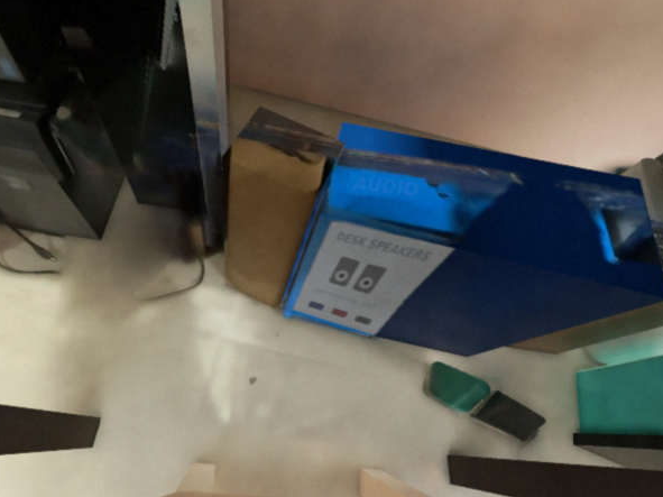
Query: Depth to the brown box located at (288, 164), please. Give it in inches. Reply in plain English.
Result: In this image, the depth of the brown box located at (288, 164) is roughly 17.2 inches.
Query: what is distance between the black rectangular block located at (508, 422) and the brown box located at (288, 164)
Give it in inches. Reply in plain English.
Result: The estimated distance from the brown box located at (288, 164) to the black rectangular block located at (508, 422) is 23.7 inches.
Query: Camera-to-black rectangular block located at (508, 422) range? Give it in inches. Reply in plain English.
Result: From the viewpoint of this photo, the black rectangular block located at (508, 422) is 27.5 inches away.
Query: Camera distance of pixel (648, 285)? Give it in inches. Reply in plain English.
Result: Pixel (648, 285) has a depth from the camera of 17.5 inches.
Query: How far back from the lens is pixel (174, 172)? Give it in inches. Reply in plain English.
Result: The depth of pixel (174, 172) is 25.3 inches.
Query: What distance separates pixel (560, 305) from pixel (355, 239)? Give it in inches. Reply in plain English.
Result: The segment joining pixel (560, 305) and pixel (355, 239) has a length of 10.8 inches.
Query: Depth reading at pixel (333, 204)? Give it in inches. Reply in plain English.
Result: In this image, the depth of pixel (333, 204) is roughly 18.6 inches.
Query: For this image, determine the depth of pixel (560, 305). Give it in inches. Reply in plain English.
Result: Looking through the camera, pixel (560, 305) is about 20.0 inches away.
